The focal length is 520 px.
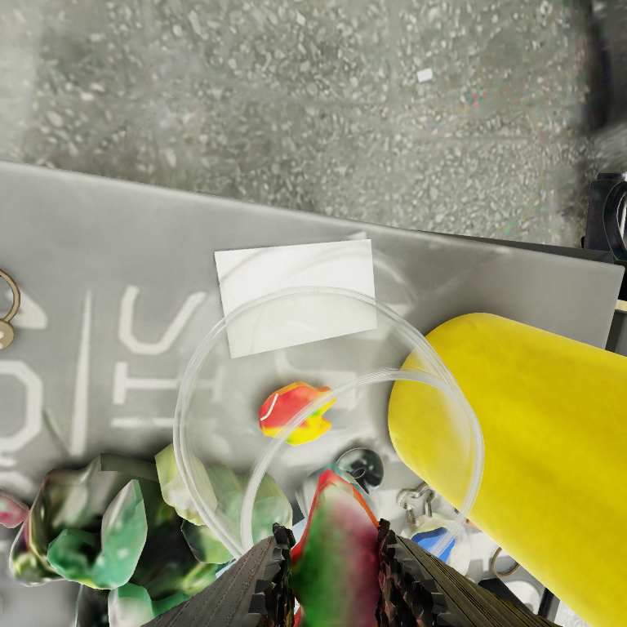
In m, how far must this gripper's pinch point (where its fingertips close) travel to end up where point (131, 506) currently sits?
0.08

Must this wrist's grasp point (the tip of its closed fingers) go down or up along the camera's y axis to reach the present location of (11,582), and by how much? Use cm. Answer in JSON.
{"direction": "down", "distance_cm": 4.9}

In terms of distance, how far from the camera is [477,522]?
186 mm

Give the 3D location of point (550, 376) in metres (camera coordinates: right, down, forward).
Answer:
(0.078, 0.021, 0.169)

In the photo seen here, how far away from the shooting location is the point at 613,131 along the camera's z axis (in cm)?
73.0

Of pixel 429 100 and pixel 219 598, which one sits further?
pixel 429 100

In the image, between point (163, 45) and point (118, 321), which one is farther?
point (163, 45)

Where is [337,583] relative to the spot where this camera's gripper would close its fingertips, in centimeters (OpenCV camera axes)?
(0.0, 0.0, -0.8)

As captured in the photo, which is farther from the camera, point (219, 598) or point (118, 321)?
point (118, 321)

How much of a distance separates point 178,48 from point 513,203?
45.8 centimetres

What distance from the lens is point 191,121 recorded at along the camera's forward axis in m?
0.52

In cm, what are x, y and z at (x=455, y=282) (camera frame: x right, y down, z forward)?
(6.2, -1.3, 22.6)

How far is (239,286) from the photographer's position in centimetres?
18.7

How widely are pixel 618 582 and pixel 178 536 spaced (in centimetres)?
13.2

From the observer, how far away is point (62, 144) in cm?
48.5

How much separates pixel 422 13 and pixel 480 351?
52.7 cm

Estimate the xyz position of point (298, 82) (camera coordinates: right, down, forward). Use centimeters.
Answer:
(-1.6, -24.7, 55.2)

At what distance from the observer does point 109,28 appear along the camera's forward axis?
47.7 centimetres

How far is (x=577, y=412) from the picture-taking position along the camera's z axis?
153mm

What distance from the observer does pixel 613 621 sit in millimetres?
133

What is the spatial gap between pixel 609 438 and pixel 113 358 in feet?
0.51

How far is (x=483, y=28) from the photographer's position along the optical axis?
616 millimetres

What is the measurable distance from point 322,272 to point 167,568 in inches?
4.62

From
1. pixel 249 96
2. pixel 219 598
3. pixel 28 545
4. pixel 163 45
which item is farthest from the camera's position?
pixel 249 96

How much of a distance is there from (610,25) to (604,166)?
0.18 metres

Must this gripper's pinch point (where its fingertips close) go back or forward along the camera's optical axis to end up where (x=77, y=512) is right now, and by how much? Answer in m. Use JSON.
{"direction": "forward", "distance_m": 0.071}

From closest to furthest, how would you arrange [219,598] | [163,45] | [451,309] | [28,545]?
[219,598], [28,545], [451,309], [163,45]
